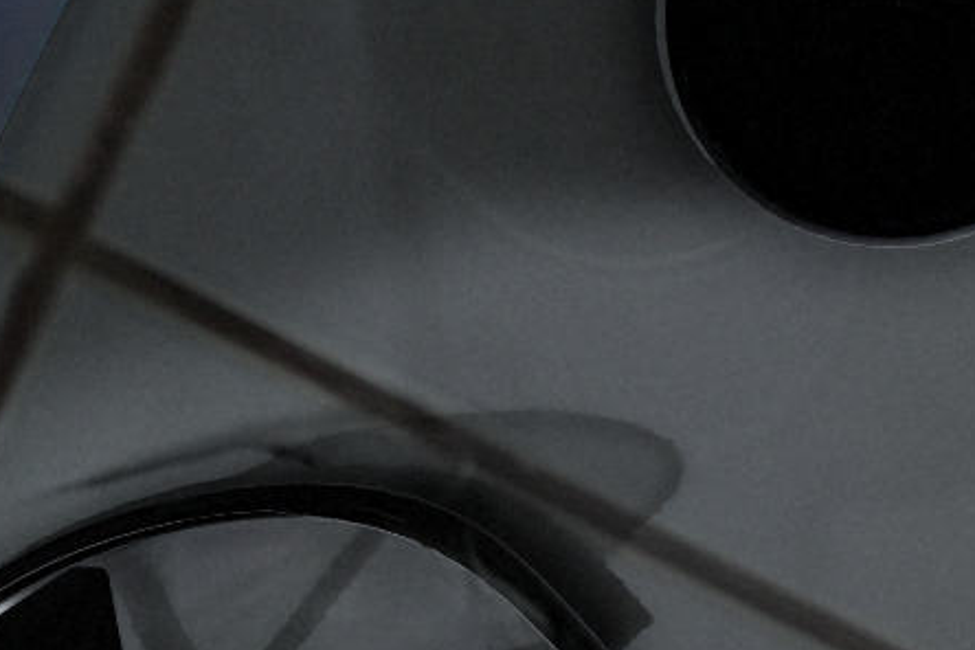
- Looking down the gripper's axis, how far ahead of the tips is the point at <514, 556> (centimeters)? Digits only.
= 7
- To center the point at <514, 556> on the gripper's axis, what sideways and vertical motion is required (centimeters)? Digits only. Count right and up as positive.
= [-1, -5]
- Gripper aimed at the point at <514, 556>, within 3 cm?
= no
